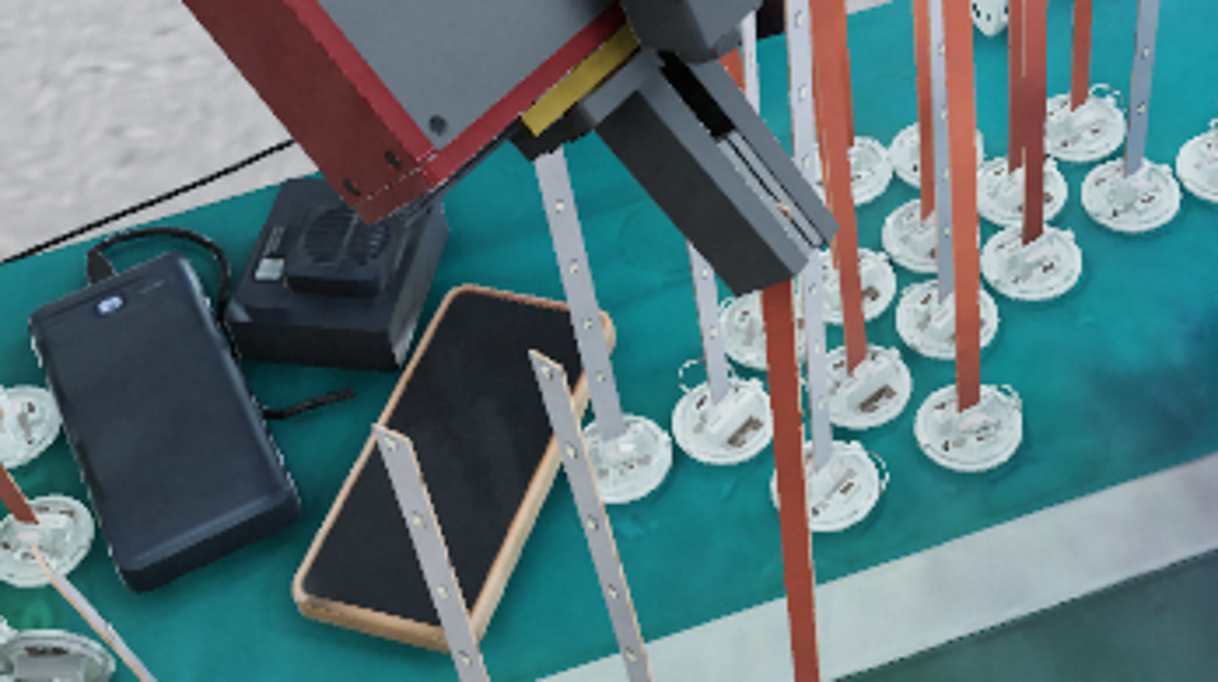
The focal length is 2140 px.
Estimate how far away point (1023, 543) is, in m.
0.810
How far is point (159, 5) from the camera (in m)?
2.273
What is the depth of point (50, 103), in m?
2.175
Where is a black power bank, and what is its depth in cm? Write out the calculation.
Location: (176, 515)
Edges: (74, 457), (247, 383)
Apparent span = √((247 - 74)² + (457 - 383)²) = 188 px
Real span ≈ 7.4 cm
Depth = focal length × real span / apparent span = 2140 × 7.4 / 188 = 84.2 cm
